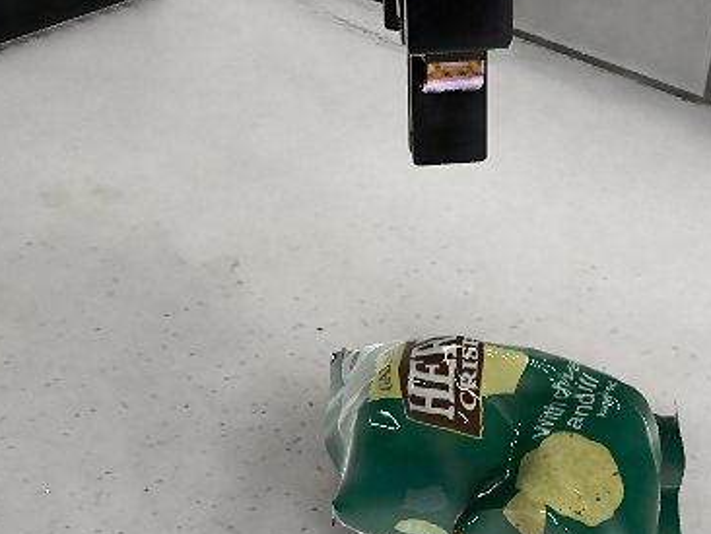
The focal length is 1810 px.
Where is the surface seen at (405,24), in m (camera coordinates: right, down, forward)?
(0.013, -0.063, 0.471)

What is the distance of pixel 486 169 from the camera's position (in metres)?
0.954

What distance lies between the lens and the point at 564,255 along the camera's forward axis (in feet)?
2.895

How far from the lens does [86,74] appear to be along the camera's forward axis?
3.353 ft

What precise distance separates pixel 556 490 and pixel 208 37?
52.2 centimetres

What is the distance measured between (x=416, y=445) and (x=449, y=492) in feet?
0.064

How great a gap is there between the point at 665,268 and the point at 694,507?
186mm

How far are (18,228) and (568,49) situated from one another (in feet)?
1.242

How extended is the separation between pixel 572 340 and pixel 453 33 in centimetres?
37.5

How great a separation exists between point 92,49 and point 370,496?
510mm

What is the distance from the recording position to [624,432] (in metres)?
0.635

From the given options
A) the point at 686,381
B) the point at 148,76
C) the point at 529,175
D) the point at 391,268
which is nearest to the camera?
the point at 686,381

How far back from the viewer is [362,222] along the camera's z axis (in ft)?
2.944

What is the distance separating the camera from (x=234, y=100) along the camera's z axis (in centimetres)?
100.6

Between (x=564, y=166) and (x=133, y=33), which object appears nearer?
(x=564, y=166)

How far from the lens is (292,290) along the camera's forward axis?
33.00 inches

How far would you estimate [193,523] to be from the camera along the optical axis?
0.689 meters

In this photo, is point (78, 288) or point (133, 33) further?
point (133, 33)

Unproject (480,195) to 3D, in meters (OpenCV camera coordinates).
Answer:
(0.064, -0.037, 0.930)

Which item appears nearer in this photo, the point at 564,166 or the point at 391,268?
the point at 391,268

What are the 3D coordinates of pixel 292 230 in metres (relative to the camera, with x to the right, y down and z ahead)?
(-0.031, -0.018, 0.886)

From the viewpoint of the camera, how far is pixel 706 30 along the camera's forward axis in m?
1.020

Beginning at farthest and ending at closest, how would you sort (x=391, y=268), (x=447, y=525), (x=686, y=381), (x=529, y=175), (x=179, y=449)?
1. (x=529, y=175)
2. (x=391, y=268)
3. (x=686, y=381)
4. (x=179, y=449)
5. (x=447, y=525)
